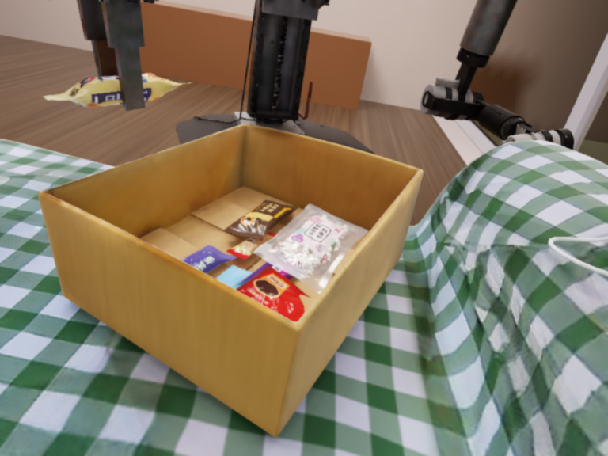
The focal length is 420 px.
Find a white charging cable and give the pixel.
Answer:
[557,251]

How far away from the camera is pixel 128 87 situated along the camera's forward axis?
13.12 inches

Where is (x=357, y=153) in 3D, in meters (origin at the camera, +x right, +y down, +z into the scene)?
(0.068, -0.096, 0.542)

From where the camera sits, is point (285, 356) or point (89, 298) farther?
point (89, 298)

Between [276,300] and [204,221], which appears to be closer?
[276,300]

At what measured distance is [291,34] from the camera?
3.658 ft

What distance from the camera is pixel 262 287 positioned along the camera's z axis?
16.12 inches

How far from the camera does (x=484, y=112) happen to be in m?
1.046

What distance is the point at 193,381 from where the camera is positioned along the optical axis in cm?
35.0

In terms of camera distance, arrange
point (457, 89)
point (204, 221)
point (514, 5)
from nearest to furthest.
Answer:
point (204, 221), point (514, 5), point (457, 89)

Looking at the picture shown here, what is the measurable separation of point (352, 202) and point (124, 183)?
0.940 ft

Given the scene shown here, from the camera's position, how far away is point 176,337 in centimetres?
33.8

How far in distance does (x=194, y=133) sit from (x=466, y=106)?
713 mm

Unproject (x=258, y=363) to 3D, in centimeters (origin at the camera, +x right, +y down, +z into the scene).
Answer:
(-3.2, 9.4, 29.4)

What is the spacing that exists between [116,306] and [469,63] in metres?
1.012

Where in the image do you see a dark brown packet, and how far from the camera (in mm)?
[267,210], 543 mm

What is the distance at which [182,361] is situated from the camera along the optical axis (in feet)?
1.140

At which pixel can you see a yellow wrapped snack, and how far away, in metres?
(96, 90), 0.327 metres

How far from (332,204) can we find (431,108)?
64.7cm

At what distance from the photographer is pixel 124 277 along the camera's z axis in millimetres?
345
